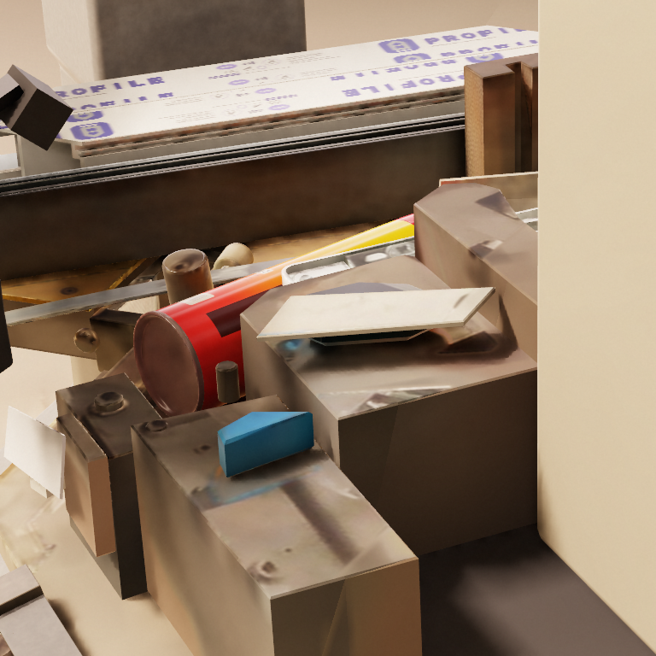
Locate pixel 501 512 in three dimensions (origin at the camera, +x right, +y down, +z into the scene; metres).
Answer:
(0.090, 0.095, 1.059)

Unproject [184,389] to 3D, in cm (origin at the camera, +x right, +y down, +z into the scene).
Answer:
(-8.2, 3.5, 117.0)

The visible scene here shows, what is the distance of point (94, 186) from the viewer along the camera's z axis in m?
1.339

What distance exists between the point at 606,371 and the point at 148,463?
24.3cm

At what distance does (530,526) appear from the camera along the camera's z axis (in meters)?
1.068

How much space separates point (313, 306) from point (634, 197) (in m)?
0.224

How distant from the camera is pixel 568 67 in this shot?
0.910 m

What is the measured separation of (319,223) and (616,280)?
506 mm

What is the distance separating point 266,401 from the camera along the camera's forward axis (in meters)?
1.065

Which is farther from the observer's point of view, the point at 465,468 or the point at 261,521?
the point at 465,468

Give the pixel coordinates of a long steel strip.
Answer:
(137, 295)

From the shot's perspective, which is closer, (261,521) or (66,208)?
(261,521)

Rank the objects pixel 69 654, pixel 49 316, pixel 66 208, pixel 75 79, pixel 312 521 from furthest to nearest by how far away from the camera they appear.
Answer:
pixel 75 79, pixel 66 208, pixel 49 316, pixel 69 654, pixel 312 521

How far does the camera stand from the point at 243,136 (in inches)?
55.34

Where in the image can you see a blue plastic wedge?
(266, 441)

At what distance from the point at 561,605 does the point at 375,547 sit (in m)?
0.120

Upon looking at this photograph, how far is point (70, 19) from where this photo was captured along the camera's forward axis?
1.671 m

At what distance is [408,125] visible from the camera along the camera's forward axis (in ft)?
4.626

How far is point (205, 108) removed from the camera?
1420mm
